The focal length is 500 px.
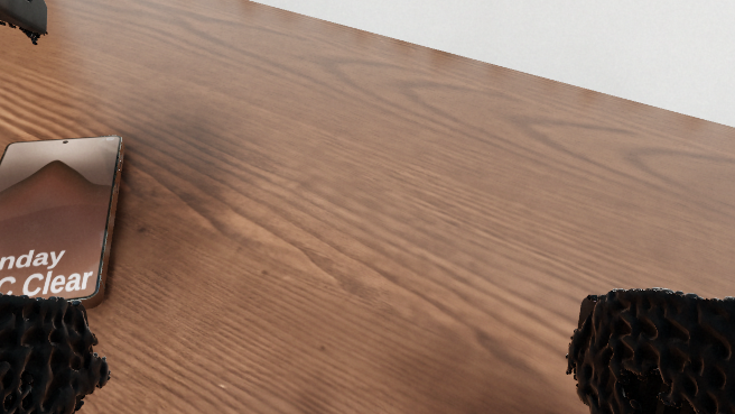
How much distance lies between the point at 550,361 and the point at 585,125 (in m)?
0.276

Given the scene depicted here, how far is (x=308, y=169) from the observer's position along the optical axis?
378mm

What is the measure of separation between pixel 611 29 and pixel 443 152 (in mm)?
220

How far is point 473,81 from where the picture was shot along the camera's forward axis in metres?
0.521

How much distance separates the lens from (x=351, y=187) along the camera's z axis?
14.36 inches

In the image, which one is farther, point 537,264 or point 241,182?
point 241,182

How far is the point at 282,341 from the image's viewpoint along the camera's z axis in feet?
0.838

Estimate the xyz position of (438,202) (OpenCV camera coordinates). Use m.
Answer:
(0.050, -0.002, 0.359)

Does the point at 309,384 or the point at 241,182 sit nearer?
the point at 309,384

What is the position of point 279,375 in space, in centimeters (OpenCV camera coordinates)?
(-4.3, 8.3, 24.0)

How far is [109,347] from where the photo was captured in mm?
244

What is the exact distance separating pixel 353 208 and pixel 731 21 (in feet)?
1.204

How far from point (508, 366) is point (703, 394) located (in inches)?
8.13

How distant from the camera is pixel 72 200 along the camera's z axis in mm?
315

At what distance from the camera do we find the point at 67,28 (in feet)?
1.795

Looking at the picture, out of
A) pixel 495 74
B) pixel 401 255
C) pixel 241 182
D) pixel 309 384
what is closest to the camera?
pixel 309 384

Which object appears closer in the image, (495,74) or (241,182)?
(241,182)

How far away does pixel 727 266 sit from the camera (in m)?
0.331

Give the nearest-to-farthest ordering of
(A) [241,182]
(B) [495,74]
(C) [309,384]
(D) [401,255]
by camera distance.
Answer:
(C) [309,384] → (D) [401,255] → (A) [241,182] → (B) [495,74]

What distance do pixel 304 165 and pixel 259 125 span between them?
0.069 m

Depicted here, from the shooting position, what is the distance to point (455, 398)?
9.37 inches

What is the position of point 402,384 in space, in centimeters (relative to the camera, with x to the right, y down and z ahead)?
(1.7, 8.7, 24.2)

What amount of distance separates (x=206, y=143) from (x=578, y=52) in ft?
1.205
